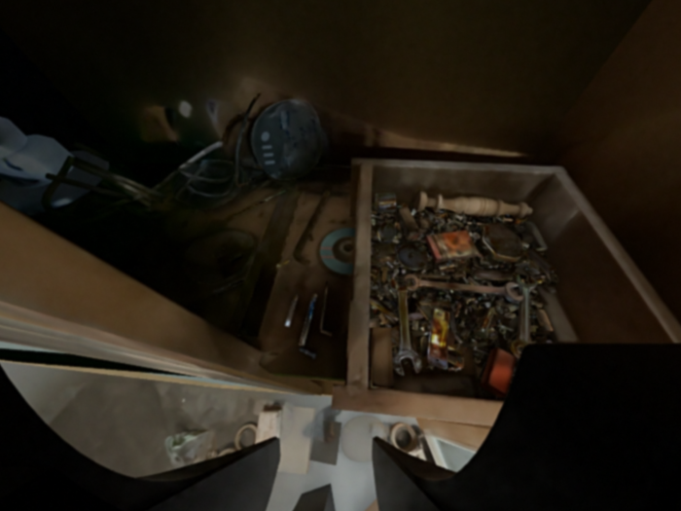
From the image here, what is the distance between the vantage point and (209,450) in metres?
1.103

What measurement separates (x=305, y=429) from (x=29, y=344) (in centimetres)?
125.1

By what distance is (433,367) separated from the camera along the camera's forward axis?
0.259 m

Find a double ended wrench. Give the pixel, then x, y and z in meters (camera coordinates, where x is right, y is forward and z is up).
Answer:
(513, 346), at (0.203, 0.252, -0.107)

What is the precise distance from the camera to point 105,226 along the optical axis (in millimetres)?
364

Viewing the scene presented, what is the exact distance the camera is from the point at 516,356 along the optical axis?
24.7 centimetres

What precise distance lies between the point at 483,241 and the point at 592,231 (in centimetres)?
11.2

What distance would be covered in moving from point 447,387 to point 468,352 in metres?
0.055

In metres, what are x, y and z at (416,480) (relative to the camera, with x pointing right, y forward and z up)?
(0.017, 0.048, -0.050)

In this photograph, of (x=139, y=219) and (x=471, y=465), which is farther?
(x=139, y=219)

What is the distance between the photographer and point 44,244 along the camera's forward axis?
9.1 centimetres

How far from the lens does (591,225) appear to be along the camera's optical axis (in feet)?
0.854

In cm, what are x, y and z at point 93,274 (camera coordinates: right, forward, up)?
(-11.5, 10.8, -1.0)

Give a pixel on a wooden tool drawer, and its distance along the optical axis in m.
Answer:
(593, 253), 0.256 m

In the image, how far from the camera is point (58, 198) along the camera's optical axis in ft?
1.106

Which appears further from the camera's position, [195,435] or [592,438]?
[195,435]

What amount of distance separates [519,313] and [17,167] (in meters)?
0.688

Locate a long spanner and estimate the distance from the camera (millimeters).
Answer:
(485,290), 286 millimeters

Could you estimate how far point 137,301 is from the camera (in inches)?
5.12
